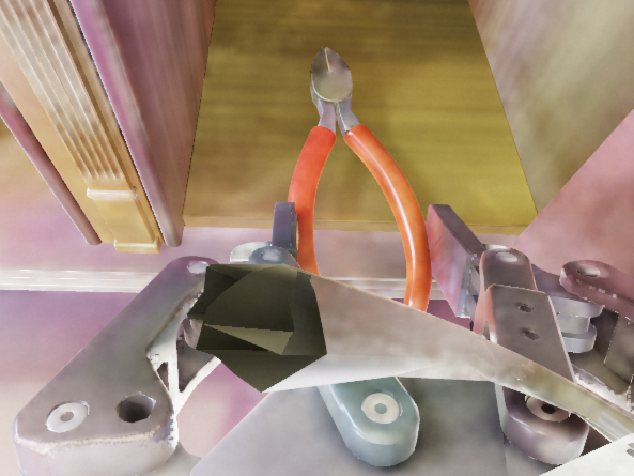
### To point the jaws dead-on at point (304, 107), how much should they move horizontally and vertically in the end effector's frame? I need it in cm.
Go 1.6 centimeters left and 2.4 centimeters up.

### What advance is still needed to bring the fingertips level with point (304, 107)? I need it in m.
0.099 meters from the fingertips.

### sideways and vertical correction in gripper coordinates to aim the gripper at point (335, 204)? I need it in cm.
Move 0.3 centimeters left and 1.2 centimeters down.

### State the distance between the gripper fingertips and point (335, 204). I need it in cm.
approx 5.0 centimeters

